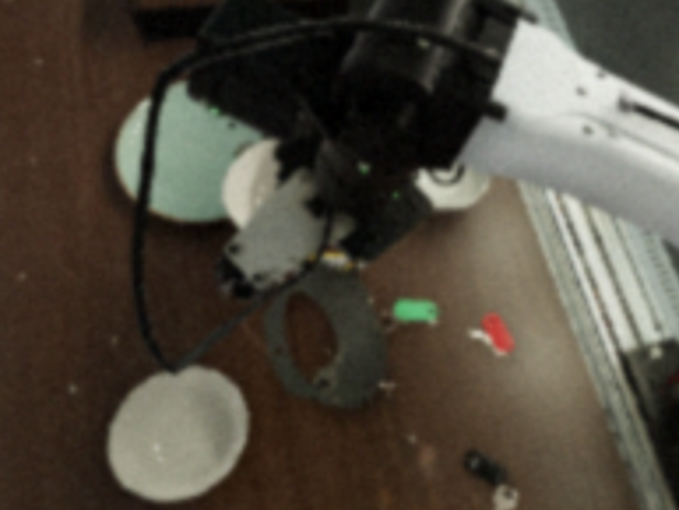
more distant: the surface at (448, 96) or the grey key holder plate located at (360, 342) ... The grey key holder plate located at (360, 342).
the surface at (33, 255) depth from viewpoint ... 0.76 m.
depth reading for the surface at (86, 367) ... 0.71 m.
